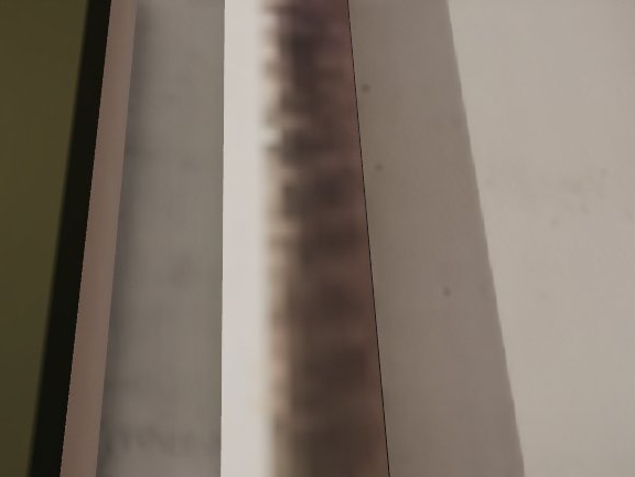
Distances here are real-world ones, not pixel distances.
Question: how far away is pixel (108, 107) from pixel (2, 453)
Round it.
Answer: ~0.12 m

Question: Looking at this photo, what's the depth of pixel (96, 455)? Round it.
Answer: ~0.25 m

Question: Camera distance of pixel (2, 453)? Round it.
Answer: ~0.21 m

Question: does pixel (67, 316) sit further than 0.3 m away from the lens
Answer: no

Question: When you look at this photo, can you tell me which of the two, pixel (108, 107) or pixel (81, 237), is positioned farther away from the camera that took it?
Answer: pixel (108, 107)

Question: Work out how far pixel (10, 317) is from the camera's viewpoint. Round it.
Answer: ~0.22 m

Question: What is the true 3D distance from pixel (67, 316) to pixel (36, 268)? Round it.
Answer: ~0.02 m

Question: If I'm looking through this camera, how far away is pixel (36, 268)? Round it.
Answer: ~0.23 m

